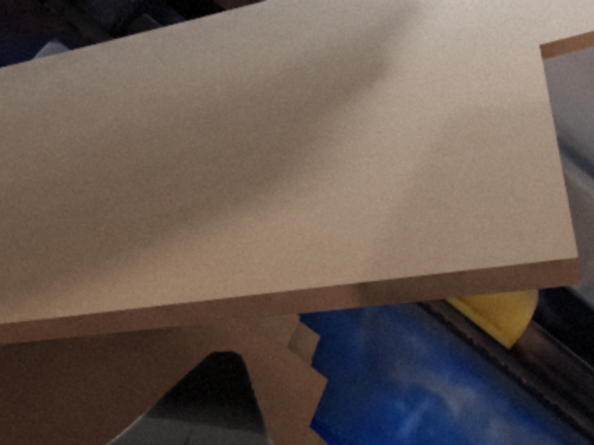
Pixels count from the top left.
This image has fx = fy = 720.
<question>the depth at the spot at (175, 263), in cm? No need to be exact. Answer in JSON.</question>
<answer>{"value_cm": 8}</answer>
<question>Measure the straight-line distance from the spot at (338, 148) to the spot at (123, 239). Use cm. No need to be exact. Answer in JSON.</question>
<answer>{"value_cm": 3}</answer>
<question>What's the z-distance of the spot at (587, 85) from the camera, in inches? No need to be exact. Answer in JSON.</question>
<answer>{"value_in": 69}</answer>
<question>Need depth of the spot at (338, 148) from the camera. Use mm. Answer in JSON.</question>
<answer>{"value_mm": 106}</answer>
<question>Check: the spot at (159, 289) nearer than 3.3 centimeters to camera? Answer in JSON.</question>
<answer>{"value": false}</answer>
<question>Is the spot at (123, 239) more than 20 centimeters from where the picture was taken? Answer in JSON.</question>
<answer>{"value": false}</answer>
